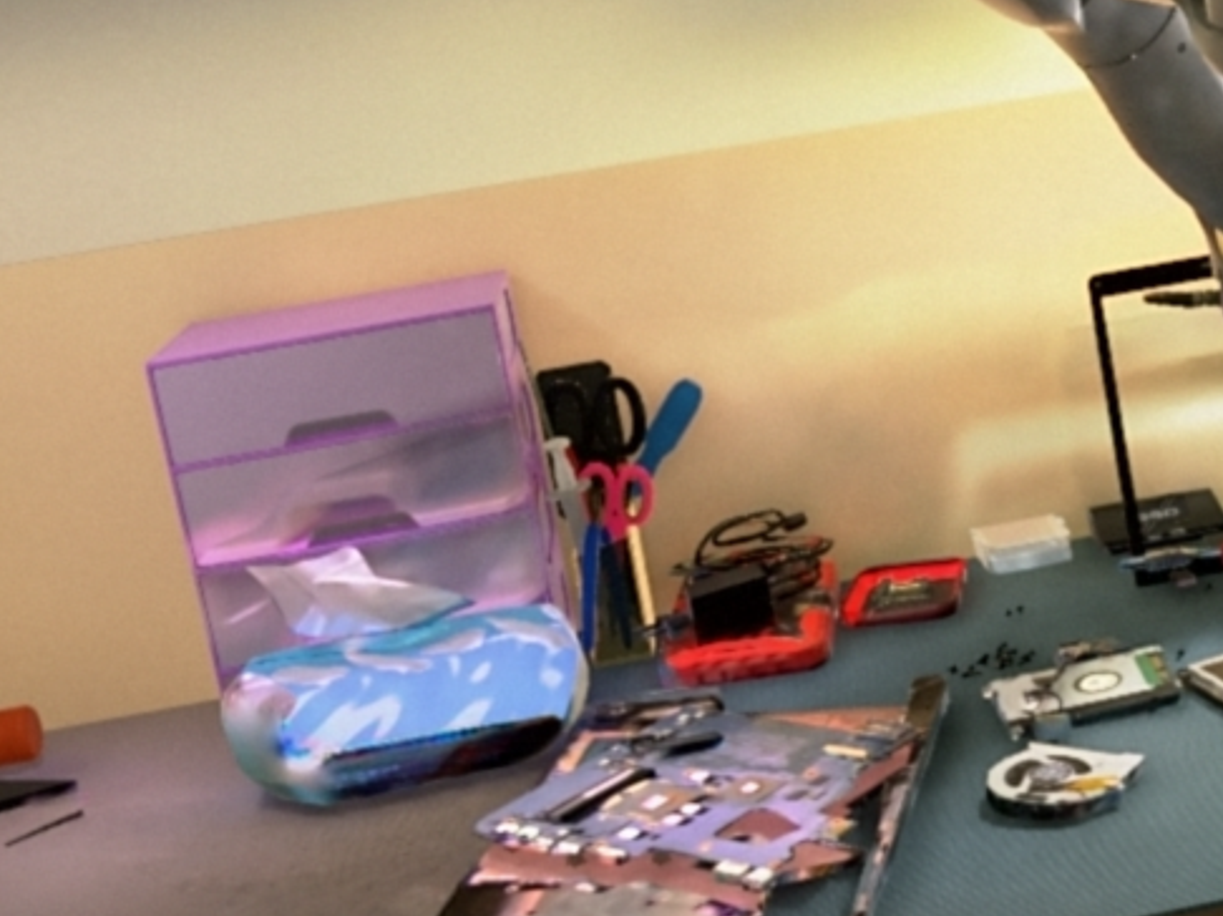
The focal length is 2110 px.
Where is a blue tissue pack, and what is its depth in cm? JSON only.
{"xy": [373, 705], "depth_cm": 128.7}
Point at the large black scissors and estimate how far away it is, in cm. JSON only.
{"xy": [595, 418], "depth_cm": 153.5}
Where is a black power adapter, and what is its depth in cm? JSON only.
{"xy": [715, 605], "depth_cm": 144.5}
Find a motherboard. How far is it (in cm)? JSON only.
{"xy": [647, 793], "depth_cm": 118.2}
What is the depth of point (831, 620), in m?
1.480
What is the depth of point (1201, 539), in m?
1.555
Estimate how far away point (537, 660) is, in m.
1.314
